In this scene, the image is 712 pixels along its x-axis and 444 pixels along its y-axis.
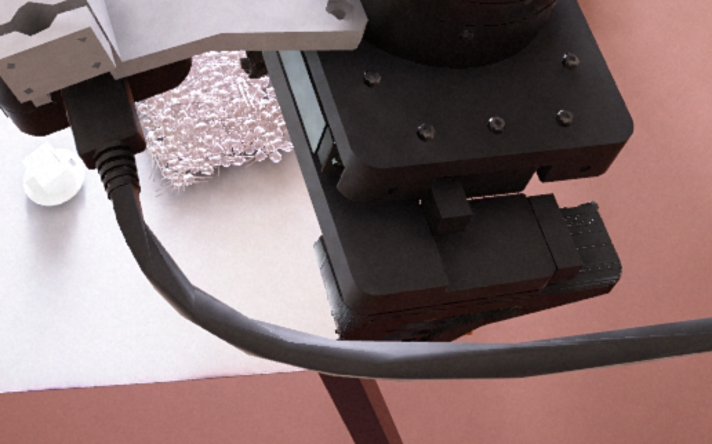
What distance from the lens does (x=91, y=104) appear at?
0.308 m

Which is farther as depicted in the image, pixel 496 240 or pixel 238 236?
pixel 238 236

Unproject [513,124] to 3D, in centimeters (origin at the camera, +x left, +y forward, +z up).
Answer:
(-3.3, 31.4, 2.0)

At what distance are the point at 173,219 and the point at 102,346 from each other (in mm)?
73

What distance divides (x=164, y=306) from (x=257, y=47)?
438 millimetres

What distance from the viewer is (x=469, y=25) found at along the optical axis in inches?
12.07

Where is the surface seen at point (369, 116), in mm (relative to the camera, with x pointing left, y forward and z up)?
(-3, 305, 21)

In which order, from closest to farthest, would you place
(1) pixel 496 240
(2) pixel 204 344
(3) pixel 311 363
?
(3) pixel 311 363, (1) pixel 496 240, (2) pixel 204 344

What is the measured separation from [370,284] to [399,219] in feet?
0.058

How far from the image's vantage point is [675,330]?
0.869 ft

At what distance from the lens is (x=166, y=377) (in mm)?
711

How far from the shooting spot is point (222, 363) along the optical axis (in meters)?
0.709

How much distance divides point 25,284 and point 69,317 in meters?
0.031

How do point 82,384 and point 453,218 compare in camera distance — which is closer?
point 453,218

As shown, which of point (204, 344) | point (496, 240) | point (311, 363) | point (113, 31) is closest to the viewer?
point (311, 363)

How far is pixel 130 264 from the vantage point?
742mm

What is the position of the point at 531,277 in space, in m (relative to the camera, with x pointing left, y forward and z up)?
(-0.037, 0.319, -0.012)

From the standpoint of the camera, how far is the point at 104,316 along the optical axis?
0.731 metres

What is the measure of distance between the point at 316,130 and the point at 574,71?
58 mm

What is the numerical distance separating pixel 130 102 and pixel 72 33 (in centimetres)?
3.8

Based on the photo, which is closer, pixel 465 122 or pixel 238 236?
pixel 465 122

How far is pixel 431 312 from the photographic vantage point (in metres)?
0.317

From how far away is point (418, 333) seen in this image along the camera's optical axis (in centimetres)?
36.9
